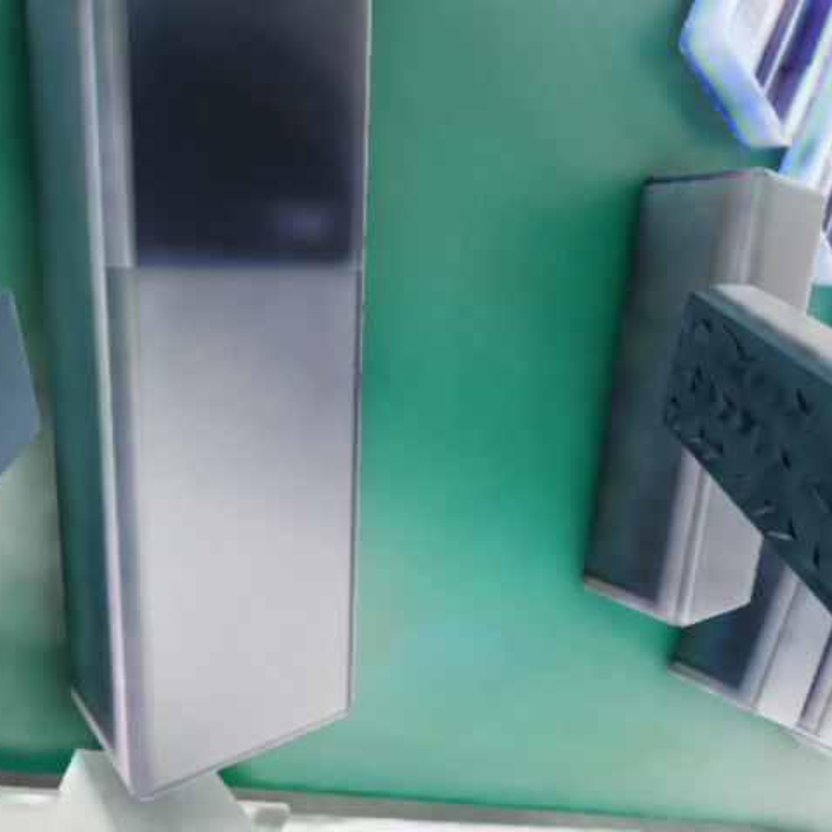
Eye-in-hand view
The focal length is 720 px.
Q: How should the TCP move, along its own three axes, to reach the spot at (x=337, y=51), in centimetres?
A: 0.2 centimeters left; 3.7 centimeters up; 6.1 centimeters forward.
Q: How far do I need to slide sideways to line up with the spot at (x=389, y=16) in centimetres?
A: 1.1 centimeters right.
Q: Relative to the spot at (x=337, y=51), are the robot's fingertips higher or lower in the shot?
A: Lower.
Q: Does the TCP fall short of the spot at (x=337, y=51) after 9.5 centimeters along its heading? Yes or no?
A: No.
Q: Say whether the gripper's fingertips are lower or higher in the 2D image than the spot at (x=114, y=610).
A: Higher.
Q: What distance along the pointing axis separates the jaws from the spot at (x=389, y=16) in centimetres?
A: About 13.0 centimeters.
